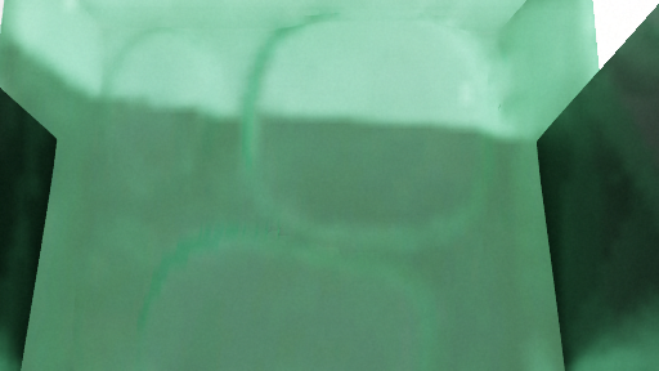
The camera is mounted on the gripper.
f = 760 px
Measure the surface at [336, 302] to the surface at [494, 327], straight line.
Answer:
0.014 m
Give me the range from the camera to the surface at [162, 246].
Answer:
0.067 m
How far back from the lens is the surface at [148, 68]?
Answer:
0.070 m
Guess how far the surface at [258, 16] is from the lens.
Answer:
0.071 m
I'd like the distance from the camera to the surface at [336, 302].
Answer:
0.063 m
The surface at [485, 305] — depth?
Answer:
0.065 m
